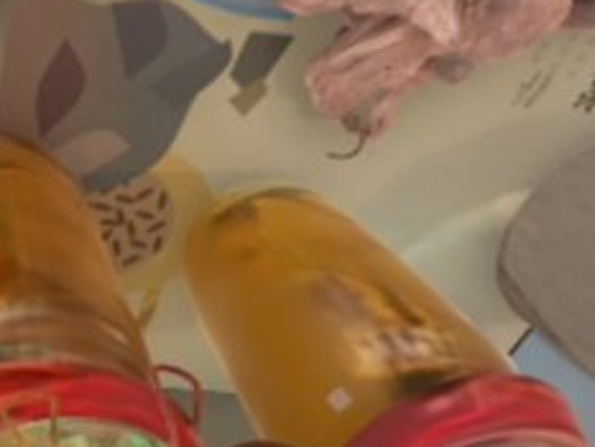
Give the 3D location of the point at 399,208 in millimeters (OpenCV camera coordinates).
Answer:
(34, -5, 317)

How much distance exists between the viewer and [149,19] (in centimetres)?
22.8

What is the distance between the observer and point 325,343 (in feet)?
0.635

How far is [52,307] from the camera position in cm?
13.8

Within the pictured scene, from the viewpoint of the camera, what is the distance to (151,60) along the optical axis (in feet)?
0.774

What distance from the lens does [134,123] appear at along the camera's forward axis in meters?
0.245

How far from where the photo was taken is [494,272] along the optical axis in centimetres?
36.1

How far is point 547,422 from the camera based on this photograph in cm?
18.0

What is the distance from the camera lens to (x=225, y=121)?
0.261 meters

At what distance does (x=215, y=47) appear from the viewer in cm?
24.4
